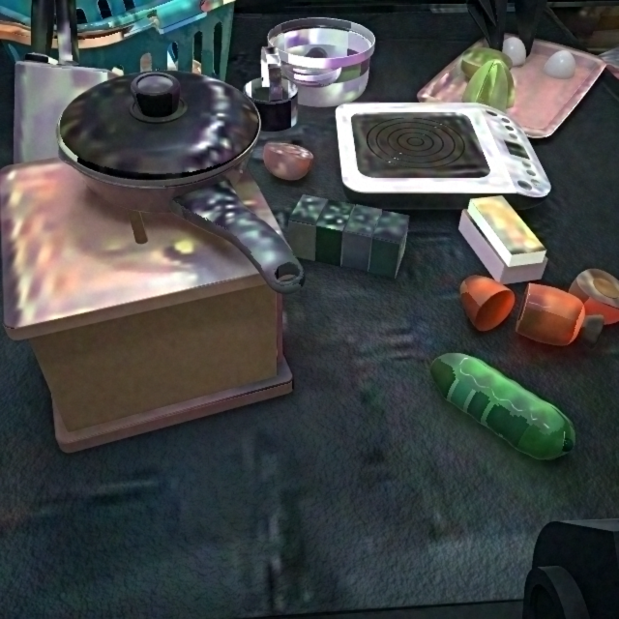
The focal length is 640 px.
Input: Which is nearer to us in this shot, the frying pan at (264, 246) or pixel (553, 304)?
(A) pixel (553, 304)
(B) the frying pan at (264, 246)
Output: B
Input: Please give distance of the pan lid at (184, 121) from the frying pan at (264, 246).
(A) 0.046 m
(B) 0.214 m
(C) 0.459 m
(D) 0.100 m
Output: D
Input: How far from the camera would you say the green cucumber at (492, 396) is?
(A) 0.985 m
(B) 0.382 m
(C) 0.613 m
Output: B
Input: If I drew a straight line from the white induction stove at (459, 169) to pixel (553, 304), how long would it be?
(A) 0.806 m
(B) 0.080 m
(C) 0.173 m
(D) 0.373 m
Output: C
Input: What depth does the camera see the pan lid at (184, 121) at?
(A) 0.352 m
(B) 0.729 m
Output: A
